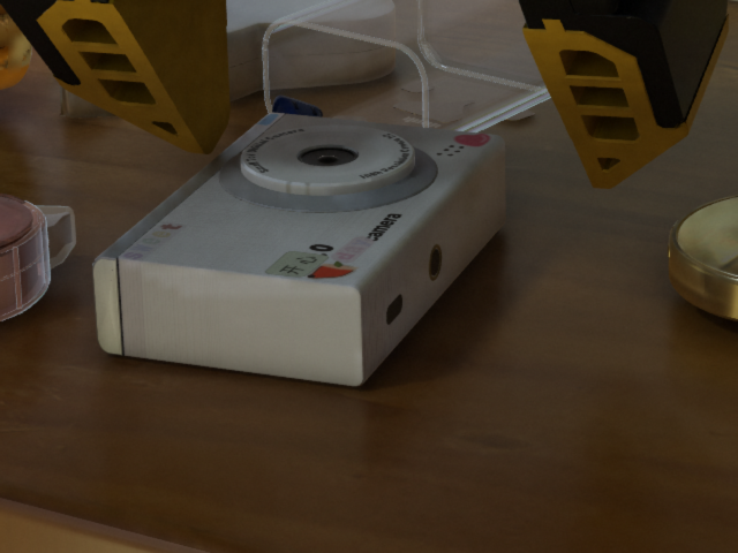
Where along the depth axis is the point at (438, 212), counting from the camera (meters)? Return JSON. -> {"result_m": 0.589}
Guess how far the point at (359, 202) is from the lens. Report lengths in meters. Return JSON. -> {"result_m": 0.588}
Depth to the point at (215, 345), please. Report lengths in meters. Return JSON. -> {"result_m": 0.566}
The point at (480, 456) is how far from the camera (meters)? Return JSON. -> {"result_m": 0.530}
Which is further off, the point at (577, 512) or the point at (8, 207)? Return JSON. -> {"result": "point at (8, 207)"}
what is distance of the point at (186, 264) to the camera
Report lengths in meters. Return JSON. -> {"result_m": 0.562}
